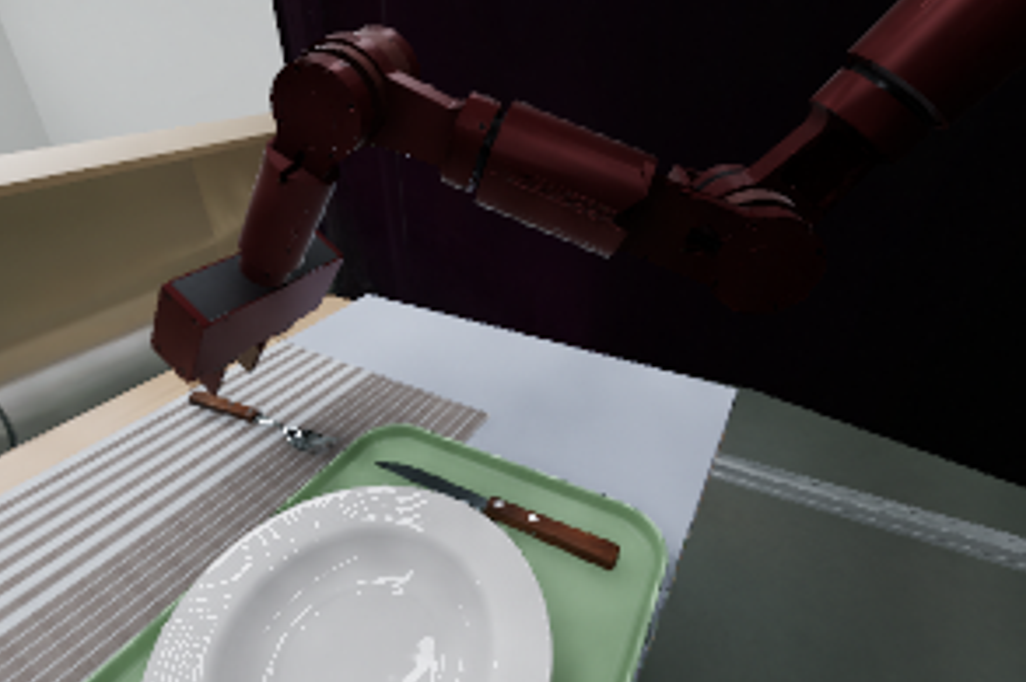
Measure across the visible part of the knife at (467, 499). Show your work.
True size ≈ 20.7 cm
Edges: (375, 462), (618, 559)
Apparent size = √((618 − 375)² + (559 − 462)²) = 262 px
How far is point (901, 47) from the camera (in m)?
0.291
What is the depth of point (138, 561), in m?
0.387
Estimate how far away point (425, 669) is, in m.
0.300
